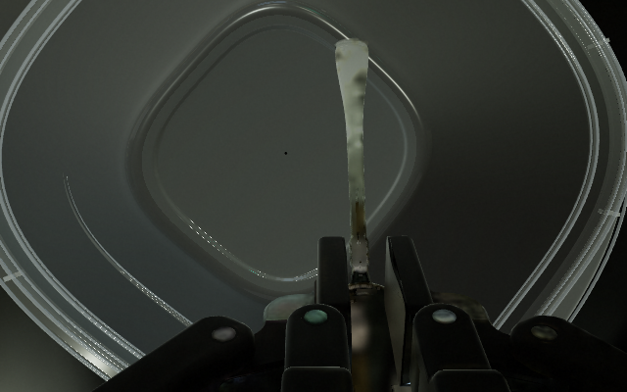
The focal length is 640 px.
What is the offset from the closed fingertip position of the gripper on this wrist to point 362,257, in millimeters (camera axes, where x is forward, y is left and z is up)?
(21, -2, 1)

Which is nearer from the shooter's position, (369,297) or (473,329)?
(473,329)

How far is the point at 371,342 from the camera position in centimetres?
19.0

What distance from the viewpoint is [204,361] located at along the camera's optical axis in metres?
0.12

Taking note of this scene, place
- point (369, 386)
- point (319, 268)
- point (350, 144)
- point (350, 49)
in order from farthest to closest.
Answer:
1. point (350, 49)
2. point (350, 144)
3. point (369, 386)
4. point (319, 268)

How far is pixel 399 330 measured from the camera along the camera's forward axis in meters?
0.15

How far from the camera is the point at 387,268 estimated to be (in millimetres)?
170

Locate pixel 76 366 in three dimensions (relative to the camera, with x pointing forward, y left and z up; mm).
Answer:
(238, 88, -63)

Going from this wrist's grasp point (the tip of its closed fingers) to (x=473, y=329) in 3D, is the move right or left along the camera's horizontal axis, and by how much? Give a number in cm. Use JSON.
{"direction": "right", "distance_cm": 1.8}

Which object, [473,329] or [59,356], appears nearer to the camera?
[473,329]

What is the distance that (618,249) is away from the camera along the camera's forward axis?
276 millimetres

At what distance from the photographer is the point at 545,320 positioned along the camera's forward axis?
0.419ft

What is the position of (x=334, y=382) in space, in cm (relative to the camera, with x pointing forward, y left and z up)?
(10.4, -0.3, -3.0)

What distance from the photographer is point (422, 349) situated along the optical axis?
4.74 inches

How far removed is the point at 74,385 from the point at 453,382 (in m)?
0.18

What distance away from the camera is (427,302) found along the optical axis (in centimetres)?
13.9

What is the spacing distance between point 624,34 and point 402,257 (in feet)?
0.59

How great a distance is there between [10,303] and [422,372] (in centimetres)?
17.4

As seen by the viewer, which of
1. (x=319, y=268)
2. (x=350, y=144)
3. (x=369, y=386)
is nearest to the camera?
(x=319, y=268)

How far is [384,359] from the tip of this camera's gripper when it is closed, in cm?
3.0

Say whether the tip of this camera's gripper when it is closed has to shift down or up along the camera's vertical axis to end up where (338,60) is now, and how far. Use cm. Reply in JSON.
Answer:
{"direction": "up", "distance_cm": 7.2}

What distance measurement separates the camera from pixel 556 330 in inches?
4.91

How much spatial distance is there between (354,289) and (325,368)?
0.09 m

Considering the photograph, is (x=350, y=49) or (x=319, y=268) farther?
(x=350, y=49)

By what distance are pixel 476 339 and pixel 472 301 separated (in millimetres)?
24

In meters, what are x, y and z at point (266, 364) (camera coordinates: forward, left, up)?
(0.124, 0.009, -0.033)

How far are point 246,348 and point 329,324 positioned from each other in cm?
1.7
